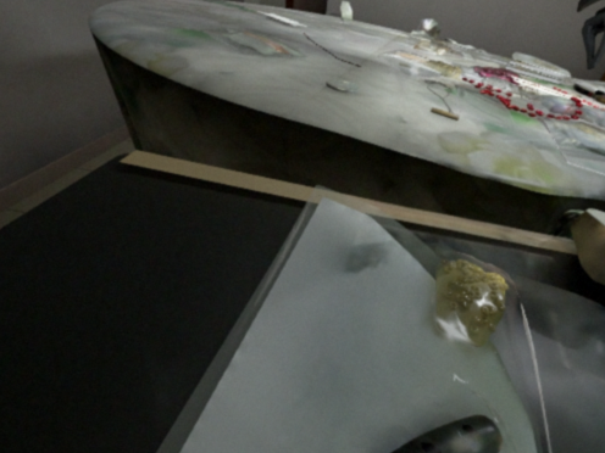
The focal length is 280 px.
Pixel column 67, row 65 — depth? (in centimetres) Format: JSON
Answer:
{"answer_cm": 134.7}
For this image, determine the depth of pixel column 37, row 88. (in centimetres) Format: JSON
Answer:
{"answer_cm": 125.1}
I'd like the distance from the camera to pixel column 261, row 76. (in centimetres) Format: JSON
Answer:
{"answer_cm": 23.4}
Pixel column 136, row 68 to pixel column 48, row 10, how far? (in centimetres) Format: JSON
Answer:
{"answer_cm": 147.8}
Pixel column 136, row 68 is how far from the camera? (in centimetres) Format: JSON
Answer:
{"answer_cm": 23.8}
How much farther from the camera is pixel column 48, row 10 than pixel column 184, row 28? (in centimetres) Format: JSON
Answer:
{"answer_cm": 90.1}
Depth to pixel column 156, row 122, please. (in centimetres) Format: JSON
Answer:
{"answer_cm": 26.6}
